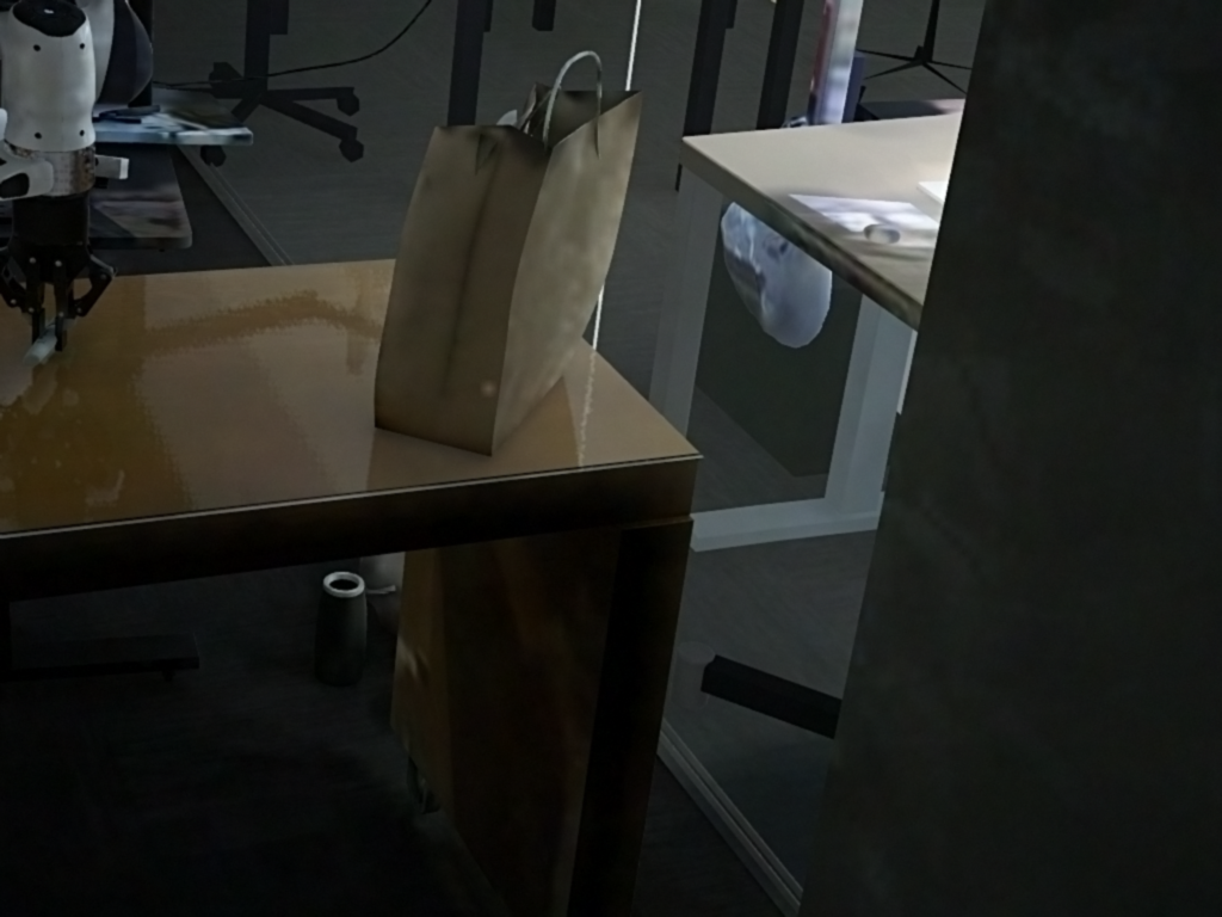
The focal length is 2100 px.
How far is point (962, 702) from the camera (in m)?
2.218
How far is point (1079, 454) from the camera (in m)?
2.002
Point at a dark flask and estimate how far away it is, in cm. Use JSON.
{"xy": [332, 652], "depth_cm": 313.5}
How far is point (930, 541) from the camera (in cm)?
224.1
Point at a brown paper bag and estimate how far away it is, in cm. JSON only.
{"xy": [557, 182], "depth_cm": 202.0}
